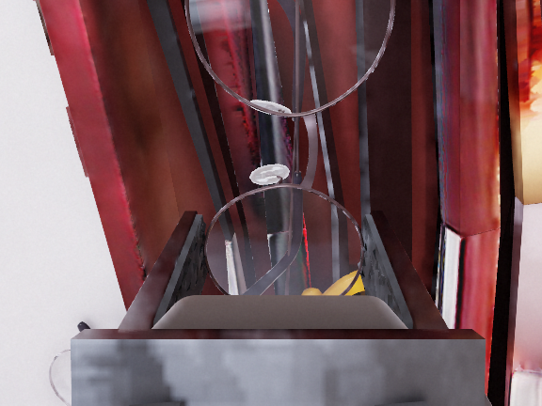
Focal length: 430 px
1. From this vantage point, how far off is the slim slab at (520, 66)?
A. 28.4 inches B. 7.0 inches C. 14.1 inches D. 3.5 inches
B.
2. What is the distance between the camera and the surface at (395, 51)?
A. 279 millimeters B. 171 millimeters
B.
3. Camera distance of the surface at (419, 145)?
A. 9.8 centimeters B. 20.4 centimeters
B.
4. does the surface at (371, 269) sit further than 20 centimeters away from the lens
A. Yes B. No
B.
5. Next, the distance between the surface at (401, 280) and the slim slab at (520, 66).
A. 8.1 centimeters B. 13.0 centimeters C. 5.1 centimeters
B.
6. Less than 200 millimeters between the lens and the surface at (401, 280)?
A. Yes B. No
A.
